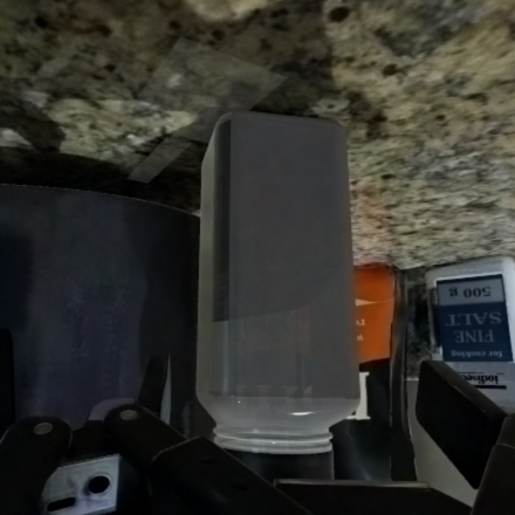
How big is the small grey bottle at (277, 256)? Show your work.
True size ≈ 13.2 cm
Opposite edges: (277, 114), (277, 453)
Size in the image = 453 − 114 = 339 px
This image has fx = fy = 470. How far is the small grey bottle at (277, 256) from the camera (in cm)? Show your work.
Distance from the camera = focal length × true size / size in the image = 470 × 13.2 / 339 = 18.3 cm
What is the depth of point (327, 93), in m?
0.185
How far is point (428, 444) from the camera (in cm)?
51.6
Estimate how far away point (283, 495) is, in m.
0.079
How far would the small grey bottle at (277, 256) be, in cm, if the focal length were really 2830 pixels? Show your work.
Distance from the camera = focal length × true size / size in the image = 2830 × 13.2 / 339 = 110.2 cm
